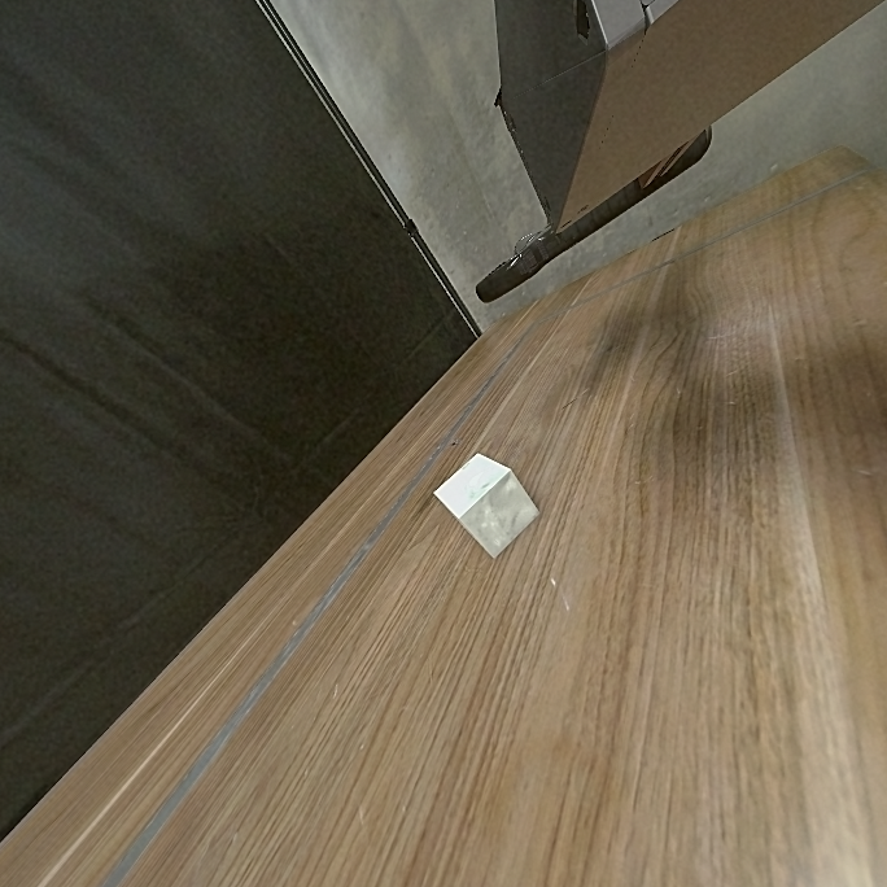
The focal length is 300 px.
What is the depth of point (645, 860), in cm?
10.0
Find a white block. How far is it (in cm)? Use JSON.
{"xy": [485, 489], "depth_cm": 21.6}
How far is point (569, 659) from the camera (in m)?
0.156
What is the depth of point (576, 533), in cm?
21.0
